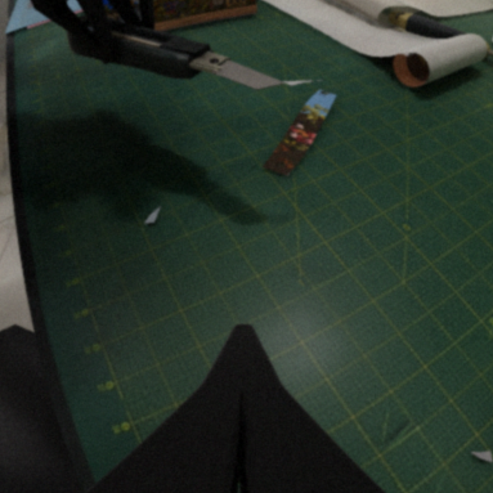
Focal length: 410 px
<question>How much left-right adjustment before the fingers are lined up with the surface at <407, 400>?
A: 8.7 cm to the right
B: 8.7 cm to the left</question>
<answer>A</answer>
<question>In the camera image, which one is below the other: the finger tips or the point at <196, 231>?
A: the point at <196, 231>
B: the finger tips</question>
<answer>B</answer>
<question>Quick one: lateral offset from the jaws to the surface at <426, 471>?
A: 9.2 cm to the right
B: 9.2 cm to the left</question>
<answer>A</answer>
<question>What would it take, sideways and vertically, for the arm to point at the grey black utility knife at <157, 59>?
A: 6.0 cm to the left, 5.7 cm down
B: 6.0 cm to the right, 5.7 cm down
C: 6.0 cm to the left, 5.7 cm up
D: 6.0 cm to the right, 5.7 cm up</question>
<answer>C</answer>
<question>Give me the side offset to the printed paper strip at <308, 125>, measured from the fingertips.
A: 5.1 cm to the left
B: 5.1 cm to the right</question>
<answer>B</answer>
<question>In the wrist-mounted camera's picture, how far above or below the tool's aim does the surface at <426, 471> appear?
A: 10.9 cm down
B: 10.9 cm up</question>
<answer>A</answer>
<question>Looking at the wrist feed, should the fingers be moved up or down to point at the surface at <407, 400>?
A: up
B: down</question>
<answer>B</answer>
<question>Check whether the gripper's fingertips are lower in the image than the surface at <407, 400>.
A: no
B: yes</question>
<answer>A</answer>
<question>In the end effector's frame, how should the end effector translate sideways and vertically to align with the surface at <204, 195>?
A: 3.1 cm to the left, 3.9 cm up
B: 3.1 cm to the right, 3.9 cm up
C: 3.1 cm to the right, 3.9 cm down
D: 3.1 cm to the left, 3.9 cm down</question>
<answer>D</answer>
